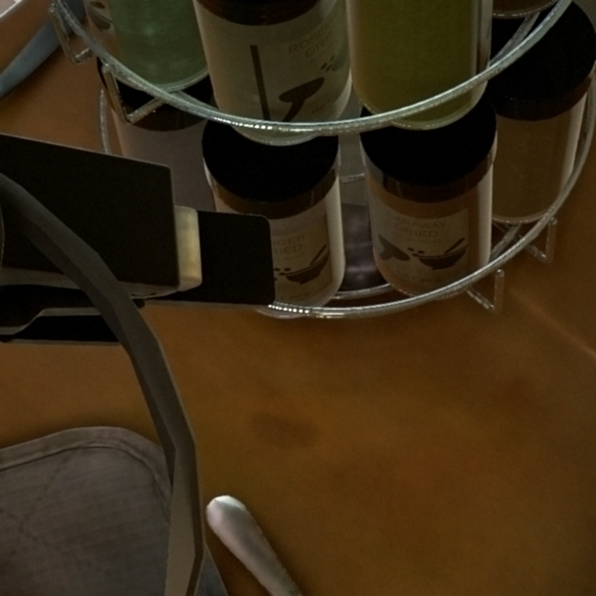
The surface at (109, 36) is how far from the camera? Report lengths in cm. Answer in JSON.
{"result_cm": 63.4}

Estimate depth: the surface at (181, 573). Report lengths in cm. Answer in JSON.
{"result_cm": 32.9}

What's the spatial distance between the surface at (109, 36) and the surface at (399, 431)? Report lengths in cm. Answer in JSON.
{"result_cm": 20.0}

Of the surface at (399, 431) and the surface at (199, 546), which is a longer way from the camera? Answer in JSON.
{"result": "surface at (399, 431)"}

